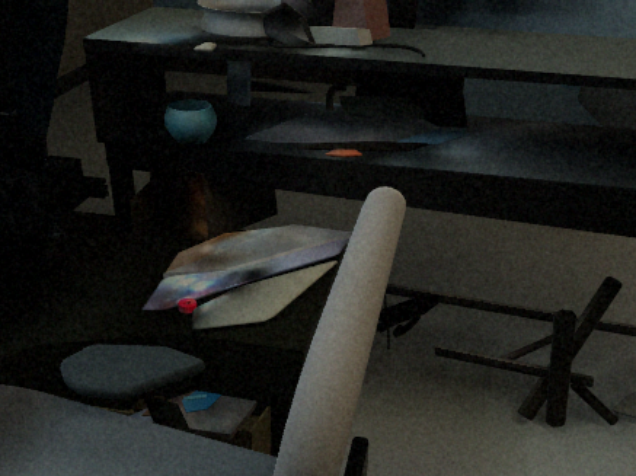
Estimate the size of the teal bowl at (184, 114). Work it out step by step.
True size ~ 10.8 cm
Edges: (164, 122), (216, 122)
Size in pixels = 216 - 164 = 52 px
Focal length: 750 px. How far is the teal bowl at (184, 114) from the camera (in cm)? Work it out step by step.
Depth = focal length * true size / size in pixels = 750 * 10.8 / 52 = 155.8 cm
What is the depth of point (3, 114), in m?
1.15
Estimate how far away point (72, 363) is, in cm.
121.1
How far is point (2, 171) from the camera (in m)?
1.20
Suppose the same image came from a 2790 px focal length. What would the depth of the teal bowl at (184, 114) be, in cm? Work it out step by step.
Depth = focal length * true size / size in pixels = 2790 * 10.8 / 52 = 579.5 cm
